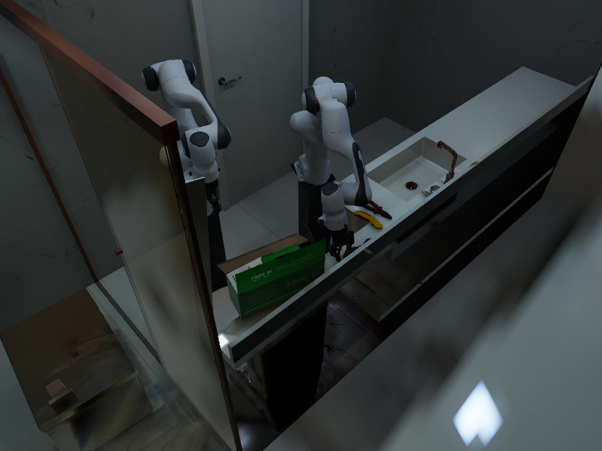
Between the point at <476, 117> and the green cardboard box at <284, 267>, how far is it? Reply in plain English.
Roughly 1.77 meters.
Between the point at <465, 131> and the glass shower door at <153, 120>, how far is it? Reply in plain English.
Roughly 2.22 meters.
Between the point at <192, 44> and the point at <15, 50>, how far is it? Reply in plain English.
Roughly 0.92 meters.
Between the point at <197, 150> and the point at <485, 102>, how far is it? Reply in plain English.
Roughly 2.08 meters.
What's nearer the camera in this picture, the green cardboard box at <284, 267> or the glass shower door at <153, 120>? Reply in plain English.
It looks like the glass shower door is nearer.
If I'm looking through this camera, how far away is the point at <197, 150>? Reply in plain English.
It's about 1.73 meters away.
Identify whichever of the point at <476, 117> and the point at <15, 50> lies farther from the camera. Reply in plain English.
the point at <476, 117>
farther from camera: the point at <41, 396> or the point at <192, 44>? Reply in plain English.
The more distant is the point at <192, 44>.
